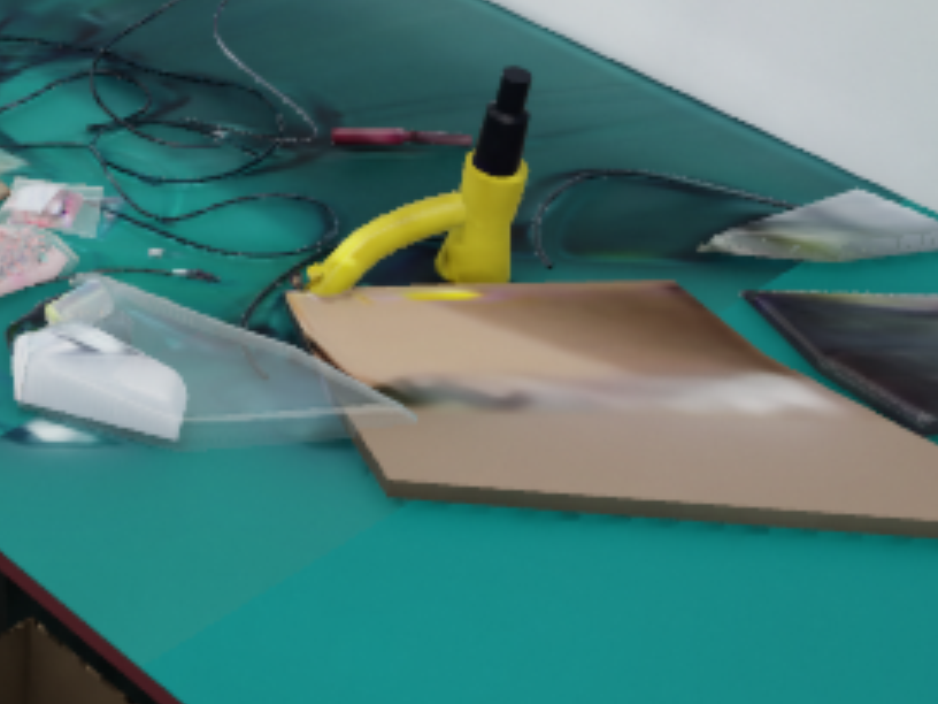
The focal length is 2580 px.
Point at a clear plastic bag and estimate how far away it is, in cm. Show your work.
Position in the image: (167, 391)
Edge pixels: (31, 332), (363, 427)
Size in pixels = sqrt((363 - 31)**2 + (427 - 332)**2) = 345 px
True size ~ 37.5 cm
Distance from the camera = focal length * true size / size in pixels = 2580 * 37.5 / 345 = 280.4 cm
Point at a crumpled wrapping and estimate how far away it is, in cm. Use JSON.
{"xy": [870, 226], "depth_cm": 307.8}
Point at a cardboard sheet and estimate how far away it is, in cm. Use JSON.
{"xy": [487, 384], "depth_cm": 281.8}
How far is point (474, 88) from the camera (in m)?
3.409
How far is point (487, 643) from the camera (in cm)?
251.1
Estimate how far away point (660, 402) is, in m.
2.795
